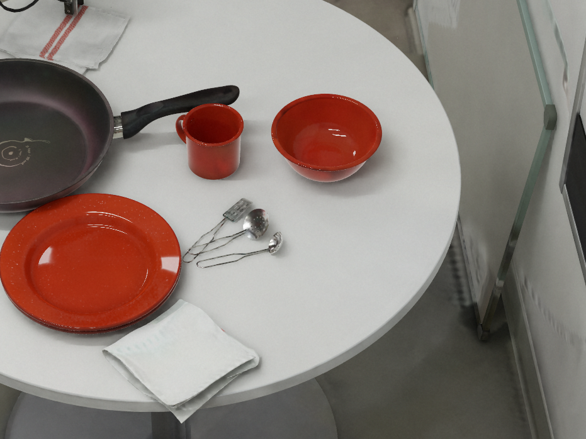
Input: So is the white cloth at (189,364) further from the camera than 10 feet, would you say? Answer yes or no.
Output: No
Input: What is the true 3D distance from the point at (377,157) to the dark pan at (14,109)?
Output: 1.9 feet
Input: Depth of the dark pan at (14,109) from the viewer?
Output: 9.4 feet
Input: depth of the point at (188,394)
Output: 8.1 feet
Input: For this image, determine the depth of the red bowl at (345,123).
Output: 9.3 feet
